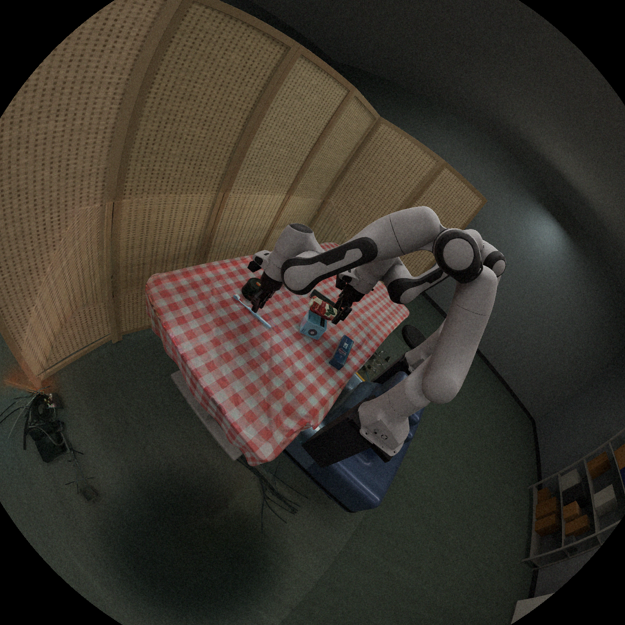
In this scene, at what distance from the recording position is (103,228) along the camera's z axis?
2.399ft

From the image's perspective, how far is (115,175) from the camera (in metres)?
0.620

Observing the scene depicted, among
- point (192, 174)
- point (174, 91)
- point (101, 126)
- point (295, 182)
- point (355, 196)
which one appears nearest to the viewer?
point (101, 126)

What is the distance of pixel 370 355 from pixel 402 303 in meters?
0.385

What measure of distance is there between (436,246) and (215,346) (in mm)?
666

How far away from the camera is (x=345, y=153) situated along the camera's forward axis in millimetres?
1498

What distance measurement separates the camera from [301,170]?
129.1 centimetres

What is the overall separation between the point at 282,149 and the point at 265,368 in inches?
40.21

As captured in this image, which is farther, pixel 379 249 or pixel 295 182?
pixel 295 182

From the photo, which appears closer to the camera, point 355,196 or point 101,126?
point 101,126

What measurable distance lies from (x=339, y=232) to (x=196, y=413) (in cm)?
158.7

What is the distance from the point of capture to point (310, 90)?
850 mm

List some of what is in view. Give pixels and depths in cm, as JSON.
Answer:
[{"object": "dark blue box", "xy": [340, 352], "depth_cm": 95.5}]

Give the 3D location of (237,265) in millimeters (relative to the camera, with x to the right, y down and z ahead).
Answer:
(-324, -205, 1064)

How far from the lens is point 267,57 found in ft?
1.996

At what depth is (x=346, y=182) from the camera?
5.525ft

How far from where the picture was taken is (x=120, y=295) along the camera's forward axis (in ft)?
3.370

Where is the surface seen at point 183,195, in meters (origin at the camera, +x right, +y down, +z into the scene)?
(-0.551, -0.497, 0.913)
